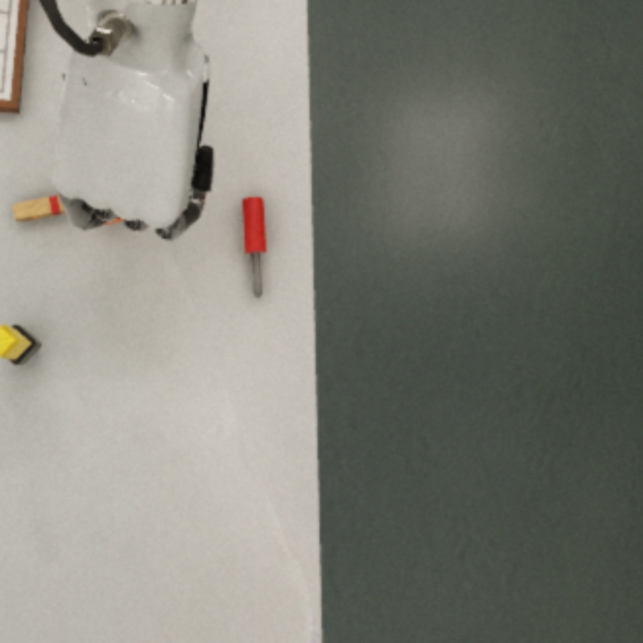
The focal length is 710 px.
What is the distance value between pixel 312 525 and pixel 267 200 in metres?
0.24

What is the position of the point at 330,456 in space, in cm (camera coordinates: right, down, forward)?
(0.9, 22.1, 126.5)

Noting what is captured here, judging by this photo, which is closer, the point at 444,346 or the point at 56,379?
the point at 56,379

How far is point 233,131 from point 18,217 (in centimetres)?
17.7

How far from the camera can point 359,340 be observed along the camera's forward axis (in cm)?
129.3

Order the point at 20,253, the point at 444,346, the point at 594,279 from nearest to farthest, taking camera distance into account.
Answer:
the point at 20,253 → the point at 444,346 → the point at 594,279

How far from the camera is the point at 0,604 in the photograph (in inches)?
18.98

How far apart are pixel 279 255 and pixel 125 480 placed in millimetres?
197

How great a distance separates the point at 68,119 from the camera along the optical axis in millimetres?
363

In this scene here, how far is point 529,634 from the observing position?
1.35 metres

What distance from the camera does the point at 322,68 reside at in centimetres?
130.5

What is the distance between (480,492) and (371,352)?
1.002ft

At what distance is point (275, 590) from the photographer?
0.54 m

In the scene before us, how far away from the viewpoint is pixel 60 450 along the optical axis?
49.7cm

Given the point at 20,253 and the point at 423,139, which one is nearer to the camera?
the point at 20,253

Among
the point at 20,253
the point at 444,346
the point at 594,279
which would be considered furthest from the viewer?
the point at 594,279

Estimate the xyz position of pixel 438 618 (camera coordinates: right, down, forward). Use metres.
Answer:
(0.186, 0.482, 1.304)

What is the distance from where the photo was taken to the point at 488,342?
1.37m

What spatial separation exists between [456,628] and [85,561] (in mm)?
958

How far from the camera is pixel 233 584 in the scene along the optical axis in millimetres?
529

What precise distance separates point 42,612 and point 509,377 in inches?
40.62

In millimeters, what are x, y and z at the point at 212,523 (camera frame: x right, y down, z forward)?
(-80, 140, 526)

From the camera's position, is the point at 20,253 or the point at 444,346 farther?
the point at 444,346
